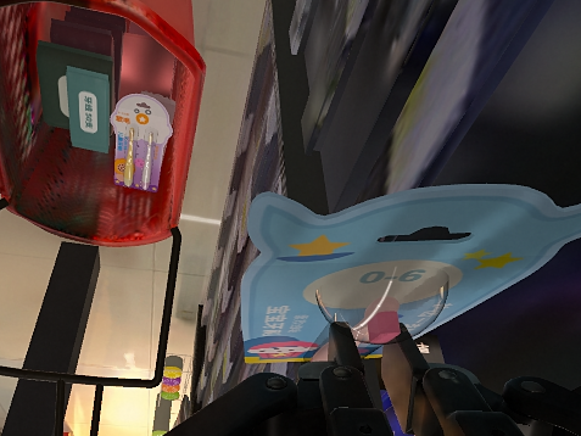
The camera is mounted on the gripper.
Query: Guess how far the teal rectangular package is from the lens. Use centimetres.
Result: 89.5 cm
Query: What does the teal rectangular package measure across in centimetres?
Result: 7.5 cm
